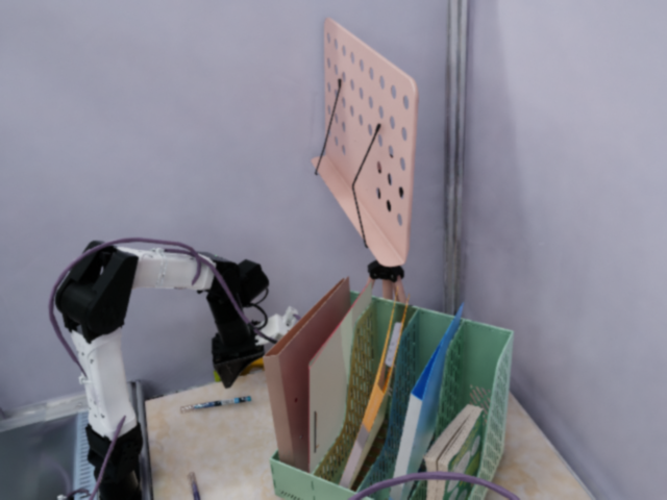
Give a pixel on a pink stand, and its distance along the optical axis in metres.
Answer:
(362, 199), 1.104 metres

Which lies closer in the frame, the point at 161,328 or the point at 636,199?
the point at 636,199

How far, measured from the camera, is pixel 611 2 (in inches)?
34.99

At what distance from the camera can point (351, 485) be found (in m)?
1.147

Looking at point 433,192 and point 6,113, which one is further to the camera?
point 433,192

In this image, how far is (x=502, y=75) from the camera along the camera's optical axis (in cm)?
119.4

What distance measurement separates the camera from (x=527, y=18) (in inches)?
42.63

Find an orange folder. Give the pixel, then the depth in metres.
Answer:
[354,467], 1.017 metres

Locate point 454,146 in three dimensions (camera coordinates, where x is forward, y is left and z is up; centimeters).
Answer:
(136.0, -24.8, 21.2)

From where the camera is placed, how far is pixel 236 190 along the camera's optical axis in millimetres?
1294

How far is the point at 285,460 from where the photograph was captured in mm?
1107

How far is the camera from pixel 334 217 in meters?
1.390

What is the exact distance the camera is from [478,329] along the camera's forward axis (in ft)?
3.572

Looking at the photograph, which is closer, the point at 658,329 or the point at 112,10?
the point at 658,329

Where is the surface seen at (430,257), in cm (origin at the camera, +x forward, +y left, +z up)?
(151.9, -22.2, -1.8)

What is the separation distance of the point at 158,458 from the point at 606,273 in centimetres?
85.3

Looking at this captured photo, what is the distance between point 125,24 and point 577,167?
76.4 cm

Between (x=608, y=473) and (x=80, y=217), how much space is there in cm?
103.4

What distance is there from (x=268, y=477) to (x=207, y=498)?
11.0cm
